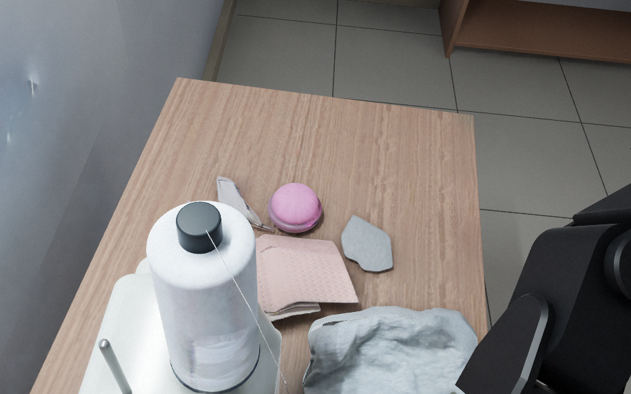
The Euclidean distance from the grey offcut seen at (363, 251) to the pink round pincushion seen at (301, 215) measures 0.09 m.
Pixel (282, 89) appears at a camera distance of 1.99 m.
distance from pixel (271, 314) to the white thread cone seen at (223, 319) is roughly 0.35 m
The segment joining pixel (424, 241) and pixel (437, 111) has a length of 0.25 m.
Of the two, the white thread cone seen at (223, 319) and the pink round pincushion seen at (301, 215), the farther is the pink round pincushion.
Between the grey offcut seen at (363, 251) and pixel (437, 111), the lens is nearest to the grey offcut seen at (363, 251).
